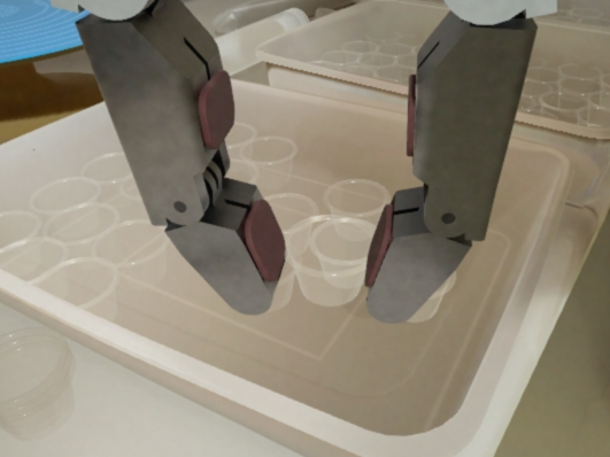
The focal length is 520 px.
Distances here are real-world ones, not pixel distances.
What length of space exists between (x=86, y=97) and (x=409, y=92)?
47.1cm

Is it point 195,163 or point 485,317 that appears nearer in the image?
point 195,163

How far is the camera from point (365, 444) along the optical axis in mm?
174

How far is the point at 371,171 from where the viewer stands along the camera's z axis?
15.98 inches

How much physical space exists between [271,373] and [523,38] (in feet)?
0.666

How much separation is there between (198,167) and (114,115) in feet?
0.103

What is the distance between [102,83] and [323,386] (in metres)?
0.174

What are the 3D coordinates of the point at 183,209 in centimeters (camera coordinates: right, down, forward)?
(-4.5, -0.7, 20.1)

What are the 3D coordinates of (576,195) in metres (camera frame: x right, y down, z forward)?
(0.209, -0.025, 0.386)

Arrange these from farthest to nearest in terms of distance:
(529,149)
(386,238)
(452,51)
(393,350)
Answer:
1. (529,149)
2. (393,350)
3. (386,238)
4. (452,51)

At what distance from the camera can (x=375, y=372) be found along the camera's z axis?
27.2 centimetres

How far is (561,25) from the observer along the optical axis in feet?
1.766

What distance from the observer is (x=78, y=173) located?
407 millimetres

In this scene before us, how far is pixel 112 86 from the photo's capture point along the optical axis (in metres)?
0.176

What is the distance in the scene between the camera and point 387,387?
10.41 inches

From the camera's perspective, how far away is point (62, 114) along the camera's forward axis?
0.525m

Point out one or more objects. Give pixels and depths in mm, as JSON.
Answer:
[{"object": "clear cup", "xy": [322, 255], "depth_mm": 270}]

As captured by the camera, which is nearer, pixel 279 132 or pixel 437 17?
pixel 279 132
